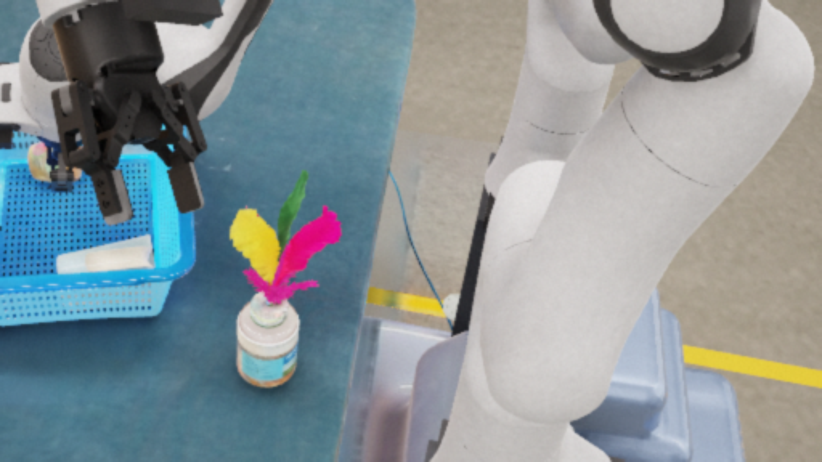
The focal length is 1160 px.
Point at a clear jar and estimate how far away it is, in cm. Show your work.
Position in the image: (260, 369)
Edge pixels: (237, 363), (296, 362)
Apparent span = sqrt((296 - 237)**2 + (363 - 362)**2) = 59 px
Real span ~ 6.5 cm
Distance from the camera = focal length * real span / apparent span = 1160 * 6.5 / 59 = 127.8 cm
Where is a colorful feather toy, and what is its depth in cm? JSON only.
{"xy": [275, 307], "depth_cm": 124.3}
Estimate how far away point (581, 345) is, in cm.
87.2
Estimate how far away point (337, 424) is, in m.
1.273
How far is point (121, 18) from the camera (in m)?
0.860
